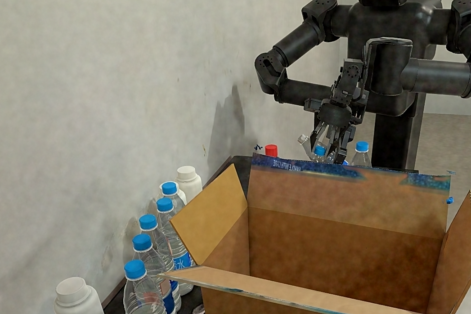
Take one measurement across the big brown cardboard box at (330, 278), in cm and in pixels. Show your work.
Real span ≈ 37.5 cm
Endpoints: (184, 247), (458, 307)
Apparent span = √((458 - 184)² + (307 - 247)²) = 280 px
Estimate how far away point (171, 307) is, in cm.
76.1
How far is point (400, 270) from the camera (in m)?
0.709
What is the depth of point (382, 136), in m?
1.674
